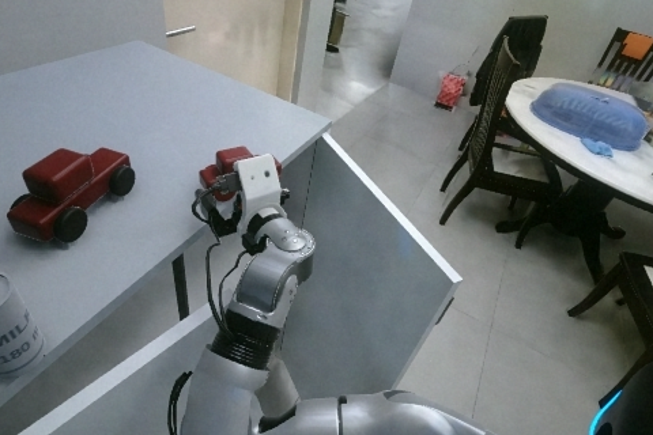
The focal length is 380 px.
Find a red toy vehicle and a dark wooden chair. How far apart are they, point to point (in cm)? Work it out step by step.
Red toy vehicle: at (76, 185), depth ≈ 47.8 cm
Dark wooden chair: at (520, 181), depth ≈ 200.6 cm
Difference across the image ≈ 133.6 cm
Depth difference = 200.6 − 47.8 = 152.8 cm
Straight-line distance = √(difference across the image² + depth difference²) = √(133.6² + 152.8²) = 203.0 cm
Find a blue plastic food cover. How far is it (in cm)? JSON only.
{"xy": [574, 116], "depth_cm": 179.4}
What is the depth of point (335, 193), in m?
0.827
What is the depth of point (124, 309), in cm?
78.0
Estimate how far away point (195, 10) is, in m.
1.332
